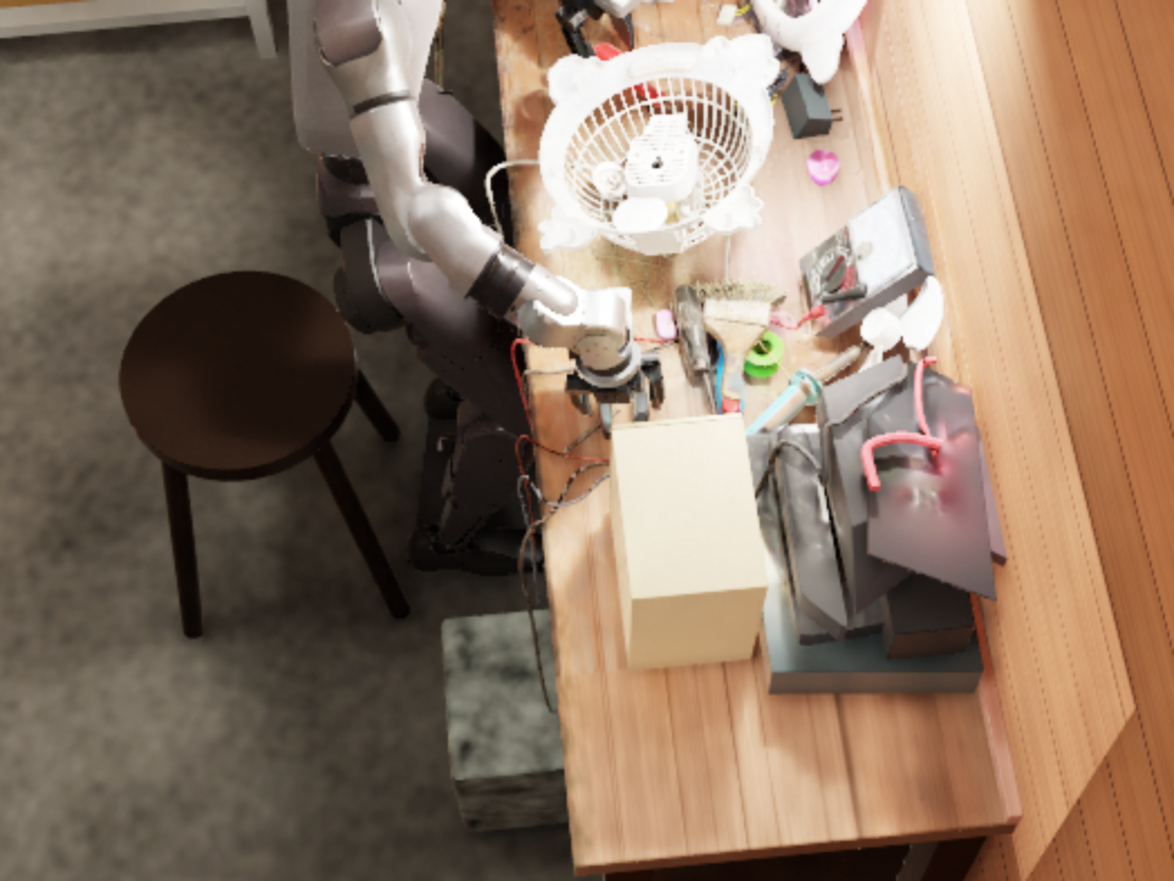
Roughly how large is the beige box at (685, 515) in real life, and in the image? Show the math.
Real size ~ 24.2 cm
Edges: (674, 419), (702, 663)
Apparent size = sqrt((702 - 674)**2 + (663 - 419)**2) = 246 px
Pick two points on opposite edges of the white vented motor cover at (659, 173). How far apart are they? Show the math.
Real size ~ 7.9 cm
Edges: (625, 166), (694, 182)
Apparent size = sqrt((694 - 625)**2 + (182 - 166)**2) = 71 px
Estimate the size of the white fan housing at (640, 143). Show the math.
Real size ~ 25.7 cm
Edges: (542, 141), (768, 146)
Apparent size = sqrt((768 - 542)**2 + (146 - 141)**2) = 226 px
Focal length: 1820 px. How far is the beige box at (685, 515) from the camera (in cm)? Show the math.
Distance = focal length * real size / apparent size = 1820 * 24.2 / 246 = 179.0 cm
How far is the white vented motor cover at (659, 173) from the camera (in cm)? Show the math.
Distance = focal length * real size / apparent size = 1820 * 7.9 / 71 = 202.5 cm
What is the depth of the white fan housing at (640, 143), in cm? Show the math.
Distance = focal length * real size / apparent size = 1820 * 25.7 / 226 = 207.0 cm
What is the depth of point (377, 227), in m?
2.06
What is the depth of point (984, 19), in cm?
160.0
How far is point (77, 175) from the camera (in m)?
2.99
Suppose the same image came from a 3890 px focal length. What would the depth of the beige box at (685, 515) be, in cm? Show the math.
Distance = focal length * real size / apparent size = 3890 * 24.2 / 246 = 382.7 cm
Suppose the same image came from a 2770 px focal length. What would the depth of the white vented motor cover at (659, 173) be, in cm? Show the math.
Distance = focal length * real size / apparent size = 2770 * 7.9 / 71 = 308.2 cm
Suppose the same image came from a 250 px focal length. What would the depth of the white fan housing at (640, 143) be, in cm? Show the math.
Distance = focal length * real size / apparent size = 250 * 25.7 / 226 = 28.4 cm
